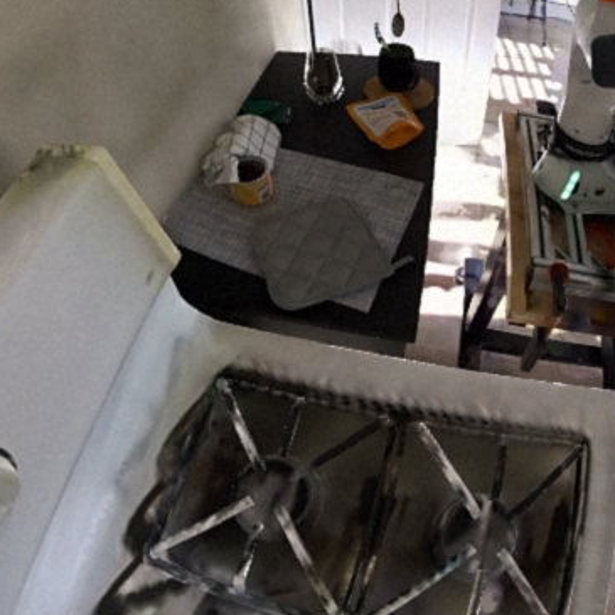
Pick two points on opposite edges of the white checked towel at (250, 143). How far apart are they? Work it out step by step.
Physical size ≈ 15.5 cm
Edges: (210, 146), (279, 142)
Size in the image = √((279 − 210)² + (146 − 142)²) = 69 px
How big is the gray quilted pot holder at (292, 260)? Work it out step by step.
Physical size ≈ 21.3 cm
Edges: (262, 271), (373, 232)
Size in the image = √((373 − 262)² + (271 − 232)²) = 118 px
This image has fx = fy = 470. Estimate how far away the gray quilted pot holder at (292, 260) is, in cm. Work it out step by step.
Depth = focal length × physical size / size in the image = 470 × 21.3 / 118 = 84.8 cm
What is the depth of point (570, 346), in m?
1.27
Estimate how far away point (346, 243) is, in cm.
82.8
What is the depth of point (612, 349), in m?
1.15
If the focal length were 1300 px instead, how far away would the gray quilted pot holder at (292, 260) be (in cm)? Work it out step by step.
Depth = focal length × physical size / size in the image = 1300 × 21.3 / 118 = 234.7 cm
